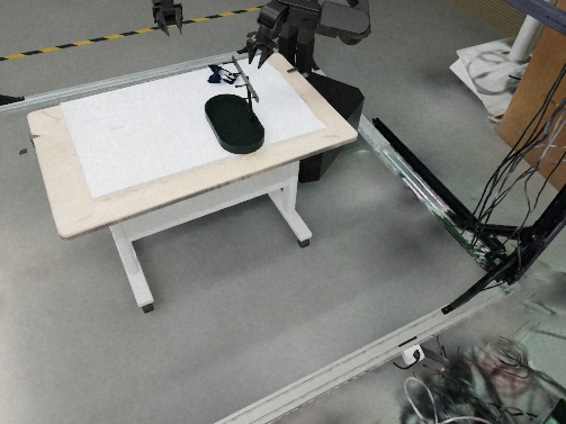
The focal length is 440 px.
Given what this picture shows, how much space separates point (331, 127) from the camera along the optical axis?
1.573 meters

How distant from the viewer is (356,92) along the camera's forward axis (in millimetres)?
2364

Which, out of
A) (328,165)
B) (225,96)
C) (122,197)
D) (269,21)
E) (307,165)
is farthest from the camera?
(328,165)

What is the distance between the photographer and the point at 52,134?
1.482 meters

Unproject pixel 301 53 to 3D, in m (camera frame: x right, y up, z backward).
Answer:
(0.082, 0.722, -2.022)

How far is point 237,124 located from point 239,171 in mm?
205

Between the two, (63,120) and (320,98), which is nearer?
(63,120)

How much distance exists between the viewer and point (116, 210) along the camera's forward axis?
1.284 metres

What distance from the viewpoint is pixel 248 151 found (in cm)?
142.2

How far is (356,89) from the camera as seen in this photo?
2384mm

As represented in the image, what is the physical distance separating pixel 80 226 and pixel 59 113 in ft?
1.785

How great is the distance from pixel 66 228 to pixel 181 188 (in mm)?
337

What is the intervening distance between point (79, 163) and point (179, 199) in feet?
1.177

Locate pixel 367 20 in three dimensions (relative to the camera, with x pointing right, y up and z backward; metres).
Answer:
(0.280, 0.636, -1.476)

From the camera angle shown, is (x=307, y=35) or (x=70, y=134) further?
(x=307, y=35)

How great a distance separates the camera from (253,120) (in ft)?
5.018

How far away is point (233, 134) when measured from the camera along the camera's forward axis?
4.876ft
